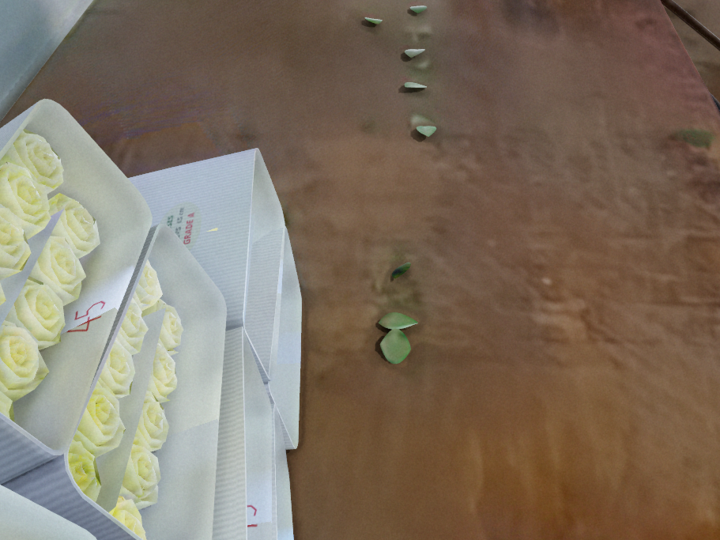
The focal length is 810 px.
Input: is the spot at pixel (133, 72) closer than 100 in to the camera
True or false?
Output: True.
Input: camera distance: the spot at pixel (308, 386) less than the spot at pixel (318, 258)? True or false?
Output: True.
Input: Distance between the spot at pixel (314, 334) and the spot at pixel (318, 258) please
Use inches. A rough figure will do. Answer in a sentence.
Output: The real-world distance between the spot at pixel (314, 334) and the spot at pixel (318, 258) is approximately 4 in.
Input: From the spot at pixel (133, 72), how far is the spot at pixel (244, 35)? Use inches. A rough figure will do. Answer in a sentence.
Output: The estimated distance from the spot at pixel (244, 35) to the spot at pixel (133, 72) is 7 in.
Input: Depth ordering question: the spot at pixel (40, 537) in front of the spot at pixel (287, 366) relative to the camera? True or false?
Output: True.
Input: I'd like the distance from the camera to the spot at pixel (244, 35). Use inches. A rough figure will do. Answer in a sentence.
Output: From the viewpoint of this photo, the spot at pixel (244, 35) is 48 in away.
